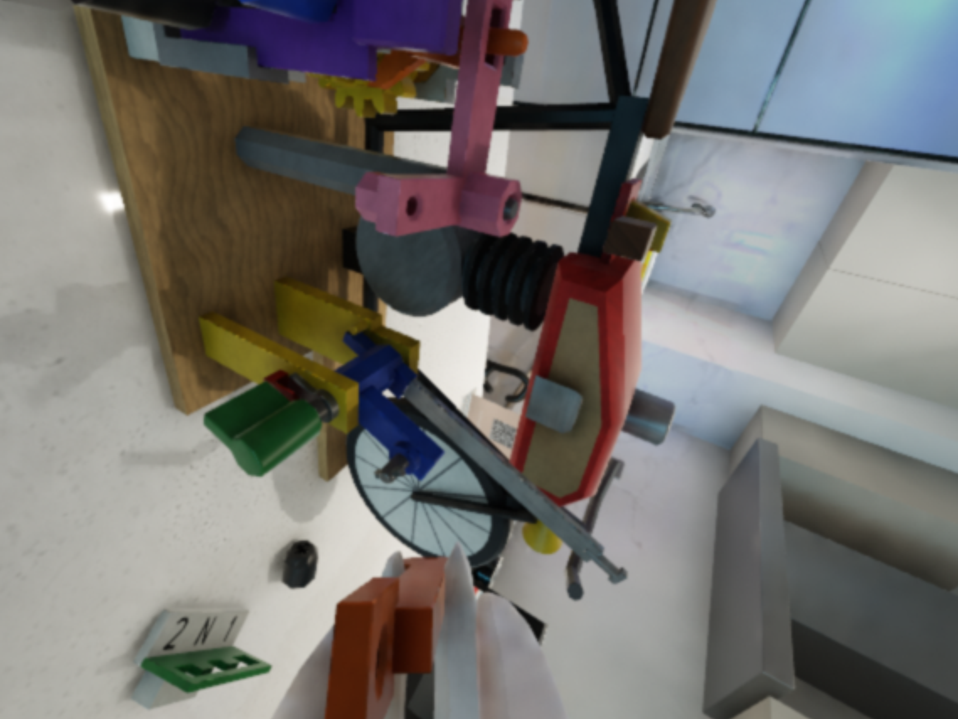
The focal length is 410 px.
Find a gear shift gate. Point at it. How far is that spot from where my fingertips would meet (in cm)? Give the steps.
Where the fingertips would meet: pixel (434, 611), depth: about 8.9 cm
Gear shift gate: pixel (170, 640), depth: about 29.1 cm
Ahead = object depth - fingertip depth = 29.1 - 8.9 = 20.2 cm
Right of the fingertips: about -20.1 cm
Down from the fingertips: about 16.0 cm
Distance = sqrt(ahead^2 + right^2 + down^2) = sqrt(20.2^2 + (-20.1)^2 + 16.0^2) = 32.7 cm
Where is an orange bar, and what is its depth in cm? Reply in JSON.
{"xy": [391, 623], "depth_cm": 6.7}
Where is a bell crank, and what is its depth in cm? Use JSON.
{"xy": [477, 196], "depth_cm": 16.0}
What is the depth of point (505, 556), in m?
1.587
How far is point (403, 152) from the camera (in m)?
0.355
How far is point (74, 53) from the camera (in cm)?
16.2
